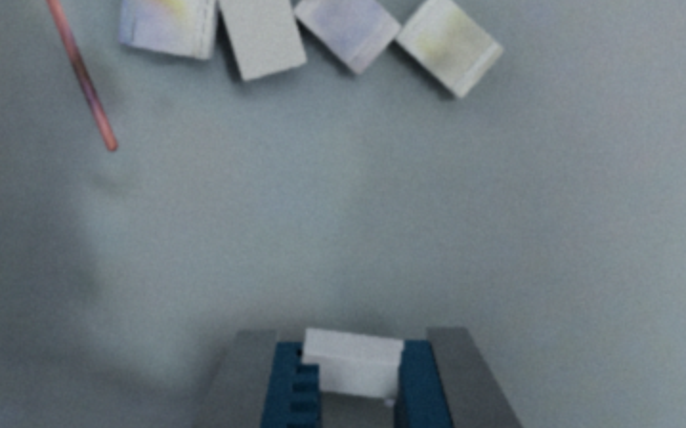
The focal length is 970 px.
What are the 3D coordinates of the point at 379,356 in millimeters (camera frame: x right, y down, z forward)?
(3, 12, 80)

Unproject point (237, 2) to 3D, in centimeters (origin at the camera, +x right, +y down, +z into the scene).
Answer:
(-1.0, -2.0, 9.4)

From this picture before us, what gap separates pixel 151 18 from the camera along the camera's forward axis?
0.095m

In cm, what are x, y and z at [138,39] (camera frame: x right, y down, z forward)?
(-2.0, -1.7, 9.6)

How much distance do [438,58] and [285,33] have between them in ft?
0.049

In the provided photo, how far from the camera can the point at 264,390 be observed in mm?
72

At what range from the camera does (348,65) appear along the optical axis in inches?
3.79

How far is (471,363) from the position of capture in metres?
0.077

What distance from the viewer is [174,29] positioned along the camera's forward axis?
9.6 cm

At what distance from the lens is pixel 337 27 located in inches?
3.76

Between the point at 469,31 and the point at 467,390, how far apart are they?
0.039m

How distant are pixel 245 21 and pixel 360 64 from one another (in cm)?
1.2

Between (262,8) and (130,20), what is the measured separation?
0.013 metres

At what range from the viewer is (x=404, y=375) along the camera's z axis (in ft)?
0.251

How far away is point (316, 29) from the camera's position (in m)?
0.096

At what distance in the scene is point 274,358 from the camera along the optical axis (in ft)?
0.264
